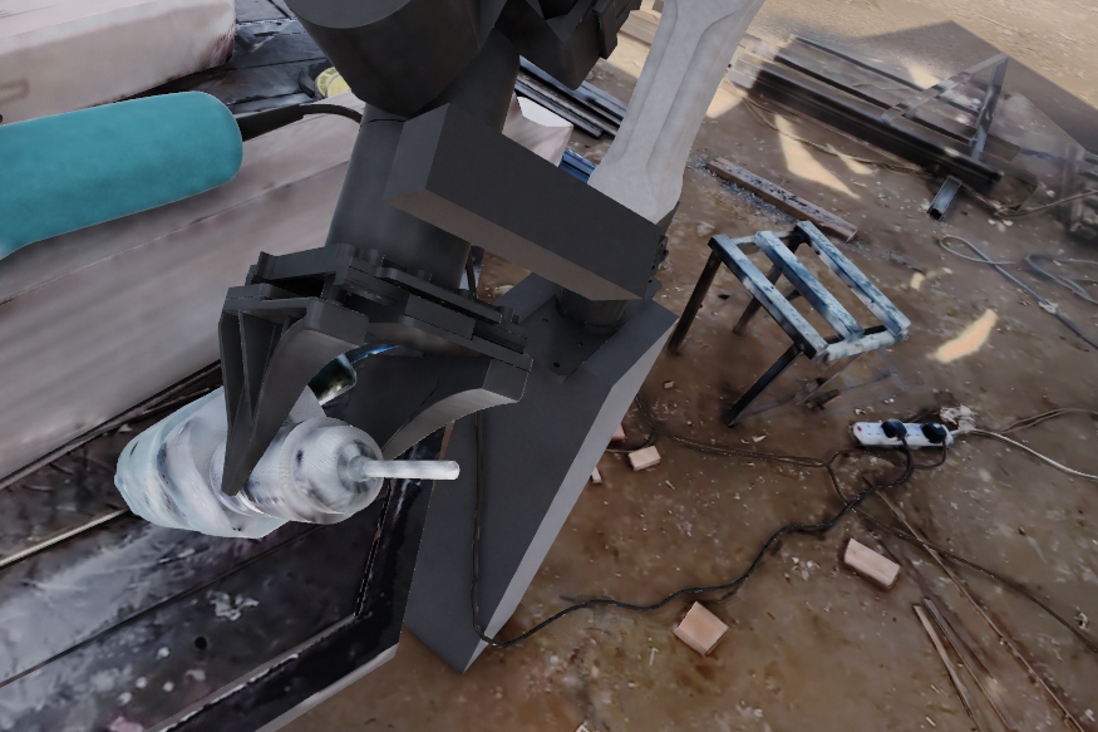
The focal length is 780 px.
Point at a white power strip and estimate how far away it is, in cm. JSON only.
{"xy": [870, 433], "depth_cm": 171.9}
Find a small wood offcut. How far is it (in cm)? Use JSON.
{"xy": [708, 624], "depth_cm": 134.1}
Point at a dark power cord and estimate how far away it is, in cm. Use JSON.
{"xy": [476, 568], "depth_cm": 99.6}
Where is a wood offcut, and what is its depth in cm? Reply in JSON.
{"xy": [867, 566], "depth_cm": 150.1}
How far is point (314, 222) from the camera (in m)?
0.608
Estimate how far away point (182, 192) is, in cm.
48.7
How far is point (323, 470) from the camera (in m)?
0.287
